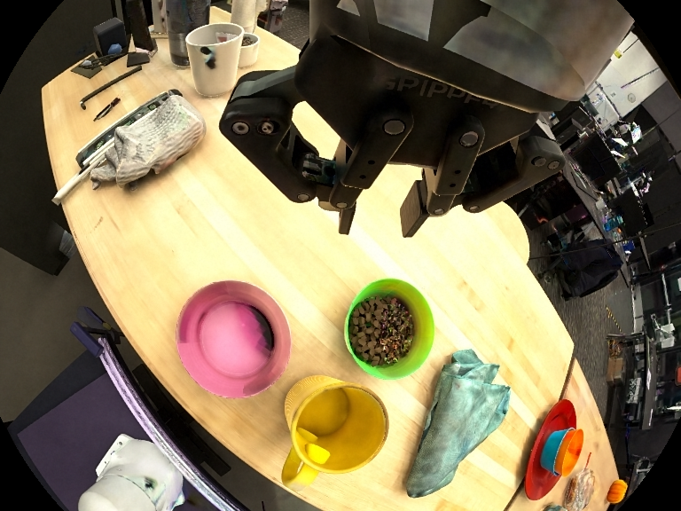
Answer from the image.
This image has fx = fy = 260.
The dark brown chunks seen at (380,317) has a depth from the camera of 0.317 metres.
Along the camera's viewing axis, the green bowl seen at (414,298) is 0.321 metres out.
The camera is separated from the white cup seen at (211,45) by 0.263 metres.
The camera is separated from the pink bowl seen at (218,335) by 0.266 metres.
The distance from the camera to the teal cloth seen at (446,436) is 0.257 metres.
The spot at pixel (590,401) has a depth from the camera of 0.452 metres.
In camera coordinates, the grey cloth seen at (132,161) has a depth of 0.244 metres.
